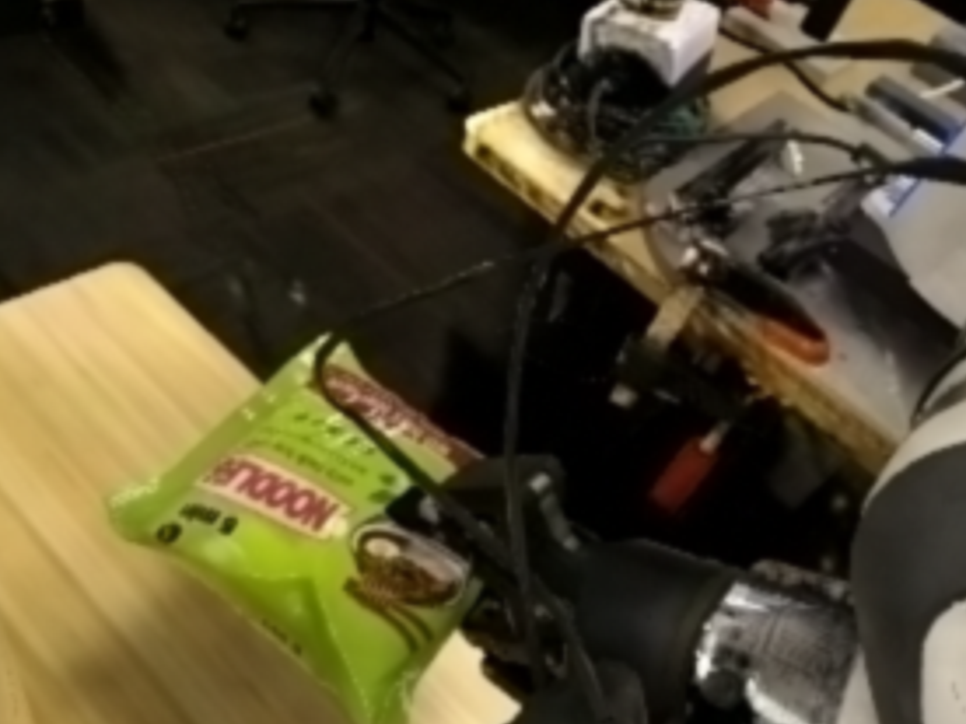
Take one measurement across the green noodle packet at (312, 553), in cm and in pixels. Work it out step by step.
Actual size: about 16.7 cm
Edge pixels: (217, 424), (412, 688)
Size in the image = sqrt((412 - 217)^2 + (688 - 424)^2) = 328 px
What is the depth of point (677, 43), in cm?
53.9
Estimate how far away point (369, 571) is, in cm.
36.5
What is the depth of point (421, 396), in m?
1.46
